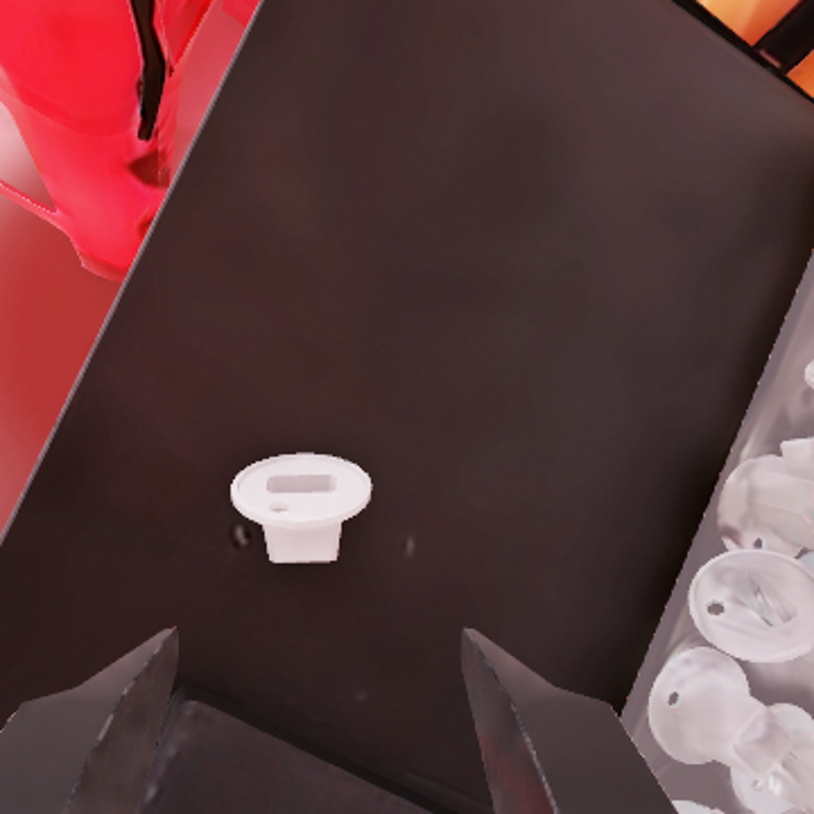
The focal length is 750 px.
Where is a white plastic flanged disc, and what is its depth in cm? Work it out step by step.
Location: (288, 485)
Edges: (235, 508), (363, 508)
Size in pixels = 363 - 235 = 128 px
Actual size ~ 2.9 cm
Distance from the camera = focal length * actual size / size in pixels = 750 * 2.9 / 128 = 17.0 cm
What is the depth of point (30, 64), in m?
0.43
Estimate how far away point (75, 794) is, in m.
0.08
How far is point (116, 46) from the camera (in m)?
0.44
